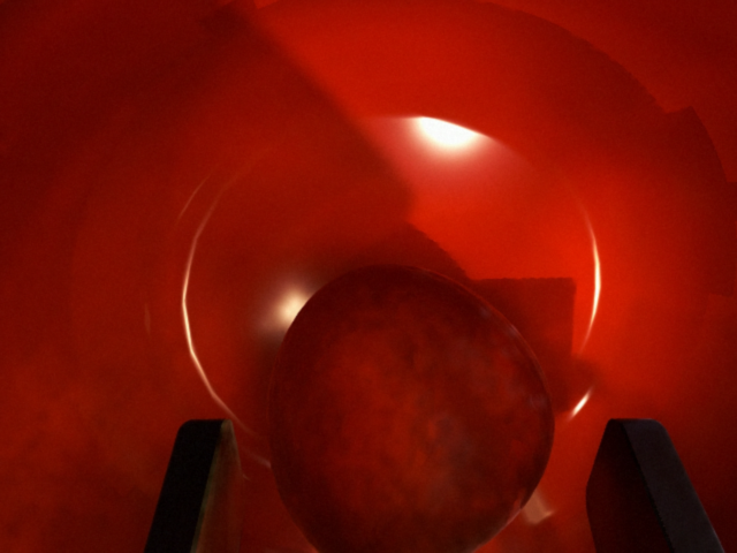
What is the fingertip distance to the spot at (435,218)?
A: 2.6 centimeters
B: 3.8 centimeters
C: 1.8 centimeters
B
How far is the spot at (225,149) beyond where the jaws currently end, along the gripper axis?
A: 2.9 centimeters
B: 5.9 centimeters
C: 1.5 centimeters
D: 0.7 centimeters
A
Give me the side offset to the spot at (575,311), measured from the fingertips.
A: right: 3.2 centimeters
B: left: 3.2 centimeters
A
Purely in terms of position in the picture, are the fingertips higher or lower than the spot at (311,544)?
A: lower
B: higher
B
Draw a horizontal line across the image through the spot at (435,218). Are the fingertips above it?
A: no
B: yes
A
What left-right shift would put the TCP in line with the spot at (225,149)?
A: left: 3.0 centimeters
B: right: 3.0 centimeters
A
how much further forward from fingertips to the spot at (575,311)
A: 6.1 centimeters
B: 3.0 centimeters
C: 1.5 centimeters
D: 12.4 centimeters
B
